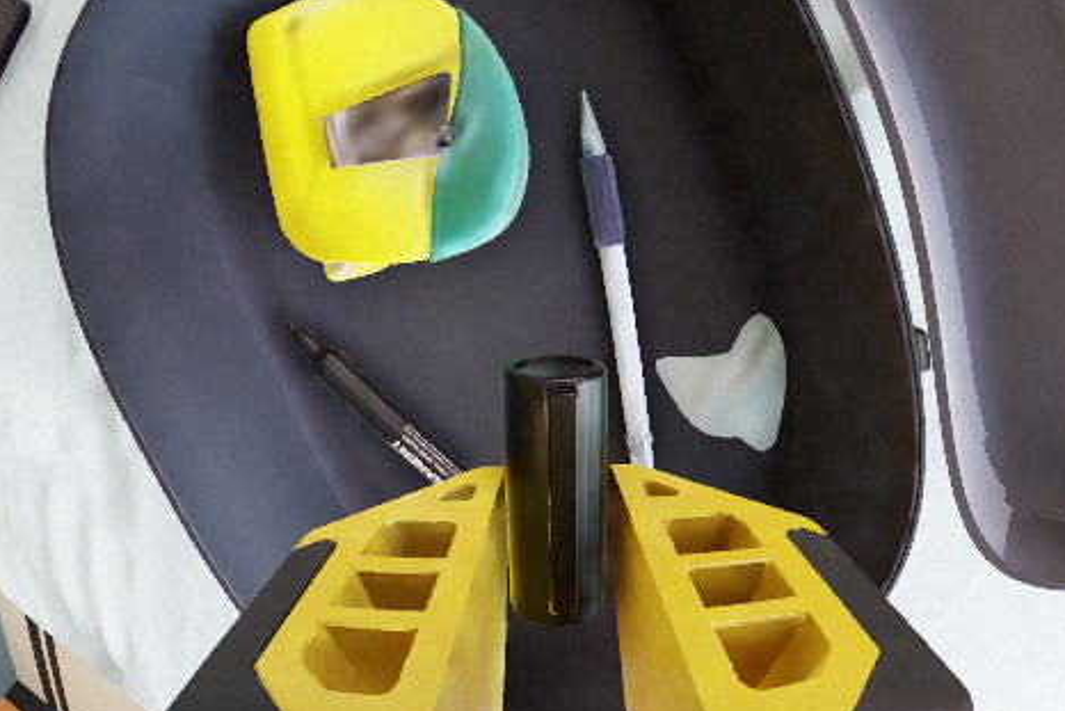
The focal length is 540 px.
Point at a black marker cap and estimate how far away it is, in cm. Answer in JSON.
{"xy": [556, 510], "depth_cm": 7.7}
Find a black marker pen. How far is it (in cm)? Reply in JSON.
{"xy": [389, 424], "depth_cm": 17.7}
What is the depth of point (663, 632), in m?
0.053
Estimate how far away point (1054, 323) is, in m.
0.106
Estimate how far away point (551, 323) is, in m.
0.179
